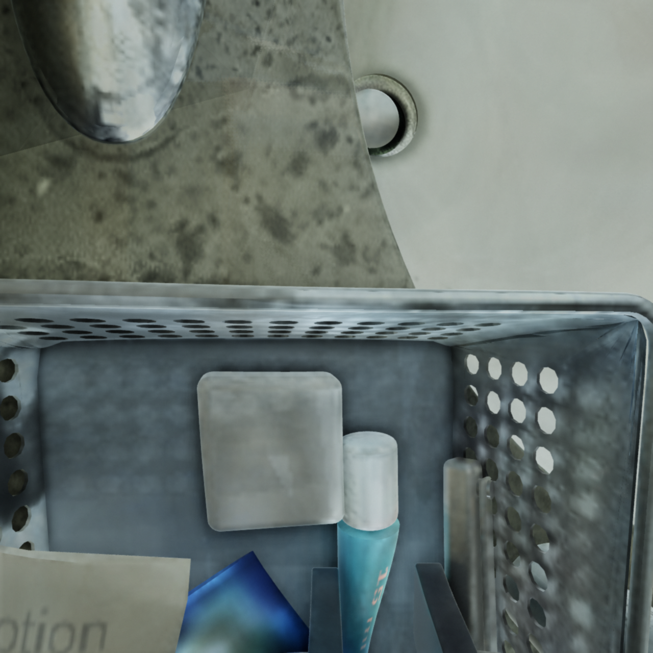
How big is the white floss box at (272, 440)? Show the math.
Real span ≈ 4.2 cm
Endpoints: (268, 371), (278, 527)
Apparent span = √((278 − 268)² + (527 − 371)²) = 156 px
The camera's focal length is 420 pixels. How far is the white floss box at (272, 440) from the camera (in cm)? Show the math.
Depth = focal length × real span / apparent span = 420 × 4.2 / 156 = 11.3 cm
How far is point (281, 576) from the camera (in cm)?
13.5
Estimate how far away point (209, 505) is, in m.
0.112
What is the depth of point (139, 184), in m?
0.123
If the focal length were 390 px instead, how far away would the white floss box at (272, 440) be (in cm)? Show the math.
Depth = focal length × real span / apparent span = 390 × 4.2 / 156 = 10.5 cm
